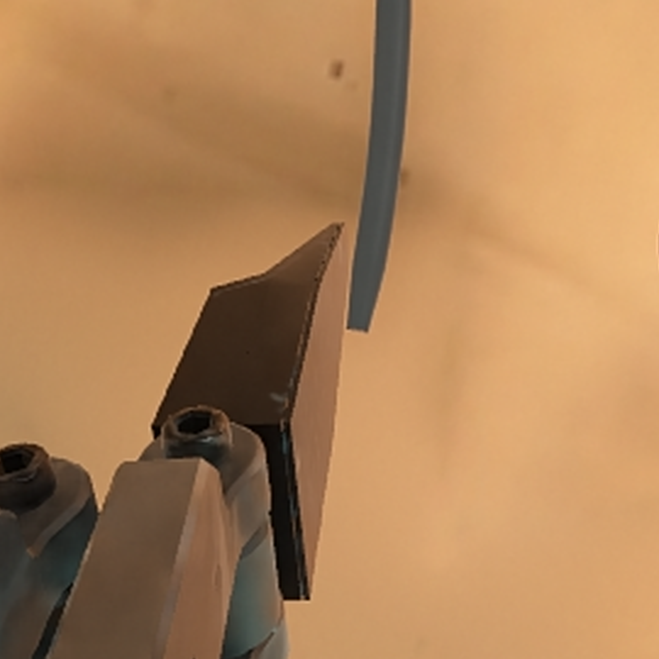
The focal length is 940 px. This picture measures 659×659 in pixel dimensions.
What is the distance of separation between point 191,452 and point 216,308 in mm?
30

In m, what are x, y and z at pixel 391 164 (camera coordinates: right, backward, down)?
(0.015, -0.225, -0.040)

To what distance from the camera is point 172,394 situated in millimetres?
86

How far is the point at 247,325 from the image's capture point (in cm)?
9.6

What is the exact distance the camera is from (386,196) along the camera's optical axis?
0.736 feet

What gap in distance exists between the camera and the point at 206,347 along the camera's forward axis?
0.092 m

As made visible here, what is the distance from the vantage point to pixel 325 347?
0.350ft

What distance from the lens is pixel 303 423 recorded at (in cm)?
8.8

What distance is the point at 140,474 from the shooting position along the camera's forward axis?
62mm

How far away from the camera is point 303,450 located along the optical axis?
88mm

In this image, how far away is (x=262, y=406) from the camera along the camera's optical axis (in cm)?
8.3

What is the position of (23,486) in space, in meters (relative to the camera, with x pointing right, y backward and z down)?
(-0.022, -0.070, 0.011)

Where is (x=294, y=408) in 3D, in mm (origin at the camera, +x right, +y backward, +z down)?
(-3, -82, 7)
